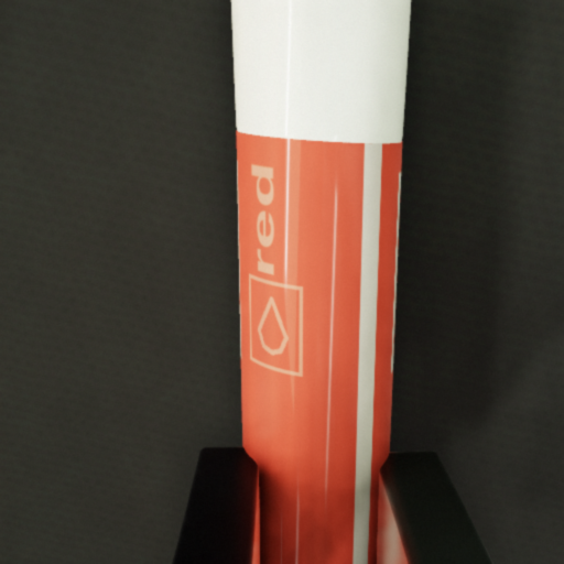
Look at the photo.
I wonder if the spot at <269, 273> is further away from the camera than the spot at <106, 522>. Write 1 for yes and 0 for no. -> 0
I want to know how far the spot at <119, 336> is from the camera. -> 3.7 inches
Estimate depth: the spot at <133, 197>. -> 3.5 inches
How much farther off is the spot at <433, 426> than the spot at <277, 65>? -> 1.4 inches
Estimate the distance between the camera and the spot at <109, 170>. -> 3.4 inches
Any idea how far the spot at <269, 273> is from the spot at <133, 197>? -> 1.2 inches
What is the distance between the spot at <277, 65> and the spot at <109, 170>, measured point to point? -> 1.4 inches
The spot at <106, 522> to the spot at <119, 336>, how far? -> 1.2 inches
